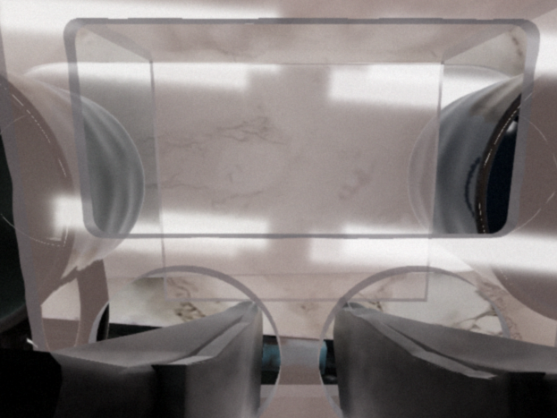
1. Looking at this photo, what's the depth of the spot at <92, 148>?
15.0 centimetres
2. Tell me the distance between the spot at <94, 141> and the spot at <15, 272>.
7.8 centimetres
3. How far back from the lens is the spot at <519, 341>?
4.0 centimetres
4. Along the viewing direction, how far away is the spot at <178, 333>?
4.6 centimetres
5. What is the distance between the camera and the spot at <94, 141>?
15.4 centimetres
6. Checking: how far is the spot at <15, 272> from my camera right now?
18.6 centimetres
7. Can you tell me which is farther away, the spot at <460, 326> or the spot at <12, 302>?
the spot at <460, 326>
